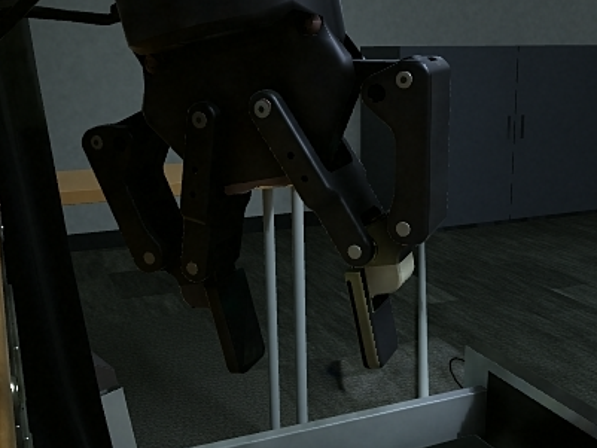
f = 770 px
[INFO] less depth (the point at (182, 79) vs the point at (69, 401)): The point at (182, 79).
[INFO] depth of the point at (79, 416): 1391mm.
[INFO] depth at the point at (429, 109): 241mm.
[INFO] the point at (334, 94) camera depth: 255mm.
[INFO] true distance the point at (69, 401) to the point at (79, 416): 47mm.
